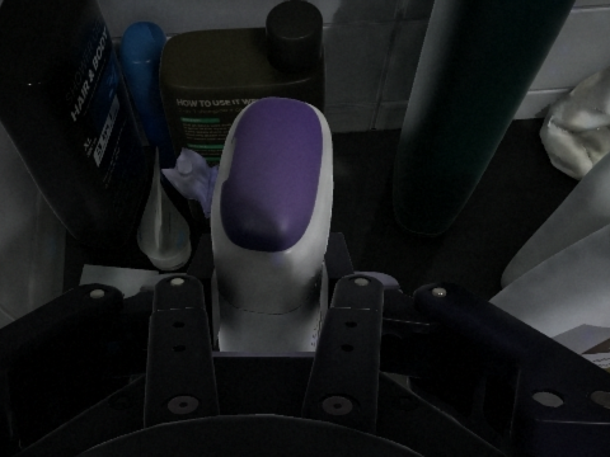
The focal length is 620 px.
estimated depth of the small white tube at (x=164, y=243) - 340 mm
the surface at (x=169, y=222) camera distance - 351 mm
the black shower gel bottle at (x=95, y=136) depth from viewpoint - 310 mm
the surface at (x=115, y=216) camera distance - 366 mm
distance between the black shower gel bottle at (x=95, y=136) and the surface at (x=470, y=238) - 242 mm
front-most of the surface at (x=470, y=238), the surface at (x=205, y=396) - The surface at (x=205, y=396)
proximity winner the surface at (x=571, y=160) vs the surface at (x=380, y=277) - The surface at (x=380, y=277)
